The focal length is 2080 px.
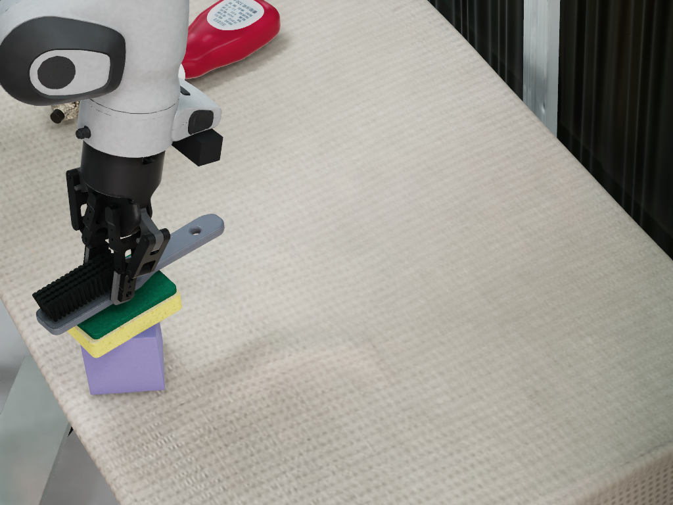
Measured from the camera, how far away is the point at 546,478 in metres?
1.932

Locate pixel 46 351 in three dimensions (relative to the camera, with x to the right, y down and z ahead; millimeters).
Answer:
(-291, 99, 2086)

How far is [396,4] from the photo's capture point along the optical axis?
2.465 meters

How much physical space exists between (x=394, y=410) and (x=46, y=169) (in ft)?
1.730

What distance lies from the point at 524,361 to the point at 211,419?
0.311m

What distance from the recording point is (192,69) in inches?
92.75

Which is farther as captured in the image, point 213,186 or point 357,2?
point 357,2

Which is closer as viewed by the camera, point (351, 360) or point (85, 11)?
point (85, 11)

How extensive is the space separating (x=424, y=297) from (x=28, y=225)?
1.442 feet

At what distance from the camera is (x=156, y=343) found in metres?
1.990

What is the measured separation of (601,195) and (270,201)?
1.154ft

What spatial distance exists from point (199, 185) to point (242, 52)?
0.676 feet

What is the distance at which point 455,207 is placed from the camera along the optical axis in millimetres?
2205

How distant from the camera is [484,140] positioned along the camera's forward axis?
2.280m

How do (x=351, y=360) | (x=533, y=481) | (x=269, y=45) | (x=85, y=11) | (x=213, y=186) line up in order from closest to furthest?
(x=85, y=11)
(x=533, y=481)
(x=351, y=360)
(x=213, y=186)
(x=269, y=45)

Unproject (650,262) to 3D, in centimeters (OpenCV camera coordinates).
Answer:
(32.1, 1.0, 213.0)

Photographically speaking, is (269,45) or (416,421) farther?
(269,45)

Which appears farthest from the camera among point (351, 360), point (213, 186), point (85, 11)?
point (213, 186)

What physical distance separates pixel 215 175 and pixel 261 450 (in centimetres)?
40.0

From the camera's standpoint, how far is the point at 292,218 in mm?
2206

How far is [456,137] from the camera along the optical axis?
7.502 ft

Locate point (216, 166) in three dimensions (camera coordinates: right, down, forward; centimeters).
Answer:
(-13.1, -9.4, 227.3)

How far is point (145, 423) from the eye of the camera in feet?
6.589
